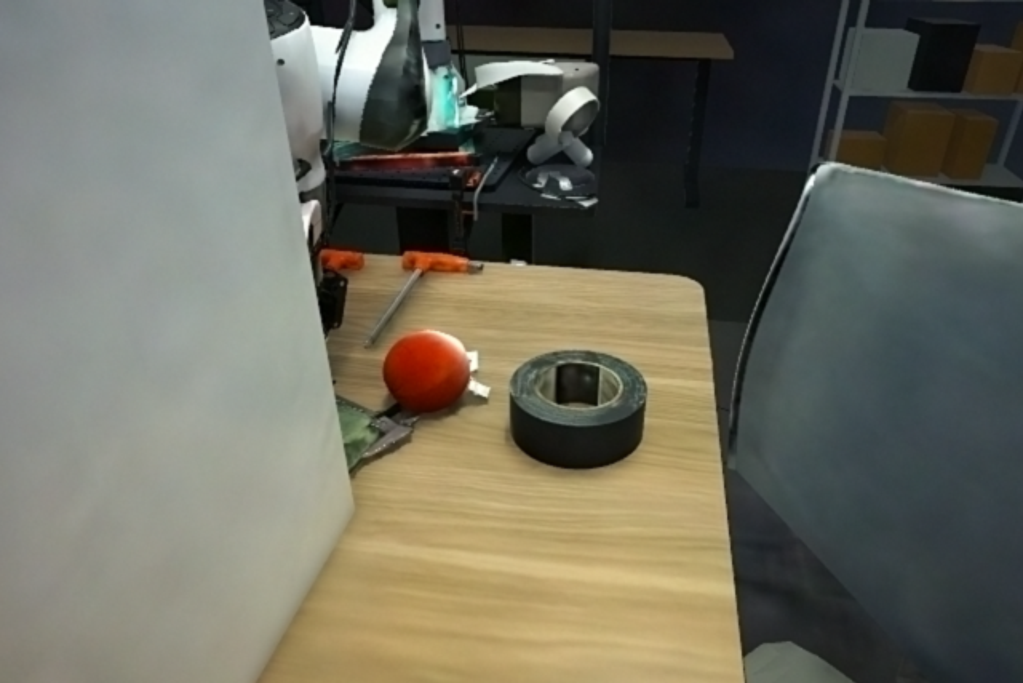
Query: Width of the black duct tape roll located at (555, 376) please. In centimetres, please. Answer in JSON.
Result: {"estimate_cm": 12.2}
Query: Need to know the nearer one: the black duct tape roll located at (555, 376) or the hand controller located at (557, 115). Answer in JSON.
Result: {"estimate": "black duct tape roll"}
